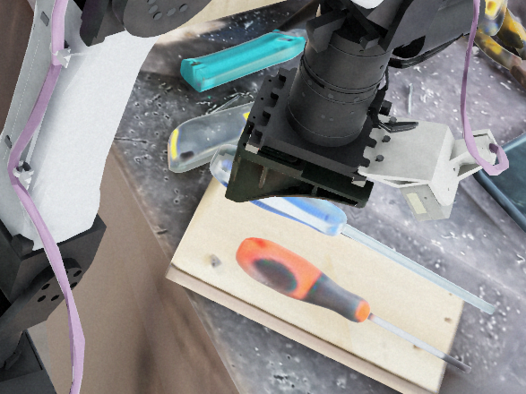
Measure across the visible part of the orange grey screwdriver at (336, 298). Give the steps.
Actual size ≈ 19.8 cm
Edges: (238, 247), (471, 368)
Size in the image = √((471 − 238)² + (368 − 247)²) = 263 px
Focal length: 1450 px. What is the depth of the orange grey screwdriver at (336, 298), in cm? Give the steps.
Distance = focal length × actual size ÷ size in the image = 1450 × 19.8 ÷ 263 = 109.2 cm
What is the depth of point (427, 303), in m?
1.123
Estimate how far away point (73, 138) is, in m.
0.805
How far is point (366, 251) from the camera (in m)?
1.139
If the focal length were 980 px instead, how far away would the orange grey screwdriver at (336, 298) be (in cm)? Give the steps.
Distance = focal length × actual size ÷ size in the image = 980 × 19.8 ÷ 263 = 73.8 cm
